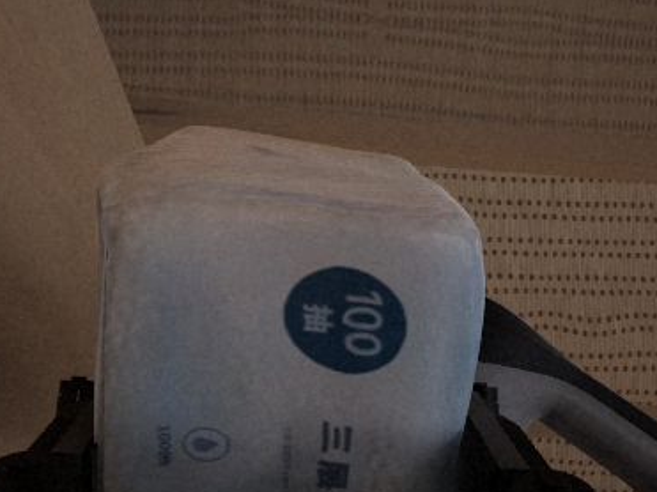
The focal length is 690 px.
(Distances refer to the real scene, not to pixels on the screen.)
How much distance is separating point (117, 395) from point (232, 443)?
0.071 ft

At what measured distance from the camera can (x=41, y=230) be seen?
508 millimetres

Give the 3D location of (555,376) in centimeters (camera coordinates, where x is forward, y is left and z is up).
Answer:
(41.6, -13.5, -7.7)

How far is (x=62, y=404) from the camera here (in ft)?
0.74

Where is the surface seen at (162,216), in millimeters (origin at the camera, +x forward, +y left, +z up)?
(108, 26, 5)

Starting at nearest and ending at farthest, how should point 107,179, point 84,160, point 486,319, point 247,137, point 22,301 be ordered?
point 107,179 → point 247,137 → point 486,319 → point 22,301 → point 84,160

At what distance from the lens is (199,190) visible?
110mm

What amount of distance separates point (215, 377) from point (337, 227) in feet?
0.11

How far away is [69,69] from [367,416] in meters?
0.51

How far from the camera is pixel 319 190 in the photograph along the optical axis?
125 millimetres

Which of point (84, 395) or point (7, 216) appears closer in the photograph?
point (84, 395)

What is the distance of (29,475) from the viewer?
0.336 feet

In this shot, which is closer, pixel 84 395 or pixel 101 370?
pixel 101 370

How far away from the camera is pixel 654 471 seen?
0.41 metres

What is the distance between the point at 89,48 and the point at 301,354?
561 mm

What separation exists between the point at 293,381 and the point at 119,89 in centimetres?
65.2

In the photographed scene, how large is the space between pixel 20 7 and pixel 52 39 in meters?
0.06

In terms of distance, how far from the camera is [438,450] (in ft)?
0.41

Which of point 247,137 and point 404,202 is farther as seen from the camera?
point 247,137

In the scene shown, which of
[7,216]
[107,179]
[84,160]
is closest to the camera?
[107,179]

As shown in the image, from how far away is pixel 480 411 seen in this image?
0.14 m

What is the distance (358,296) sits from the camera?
0.381ft

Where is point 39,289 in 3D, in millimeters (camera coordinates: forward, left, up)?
(510, 215, -32)
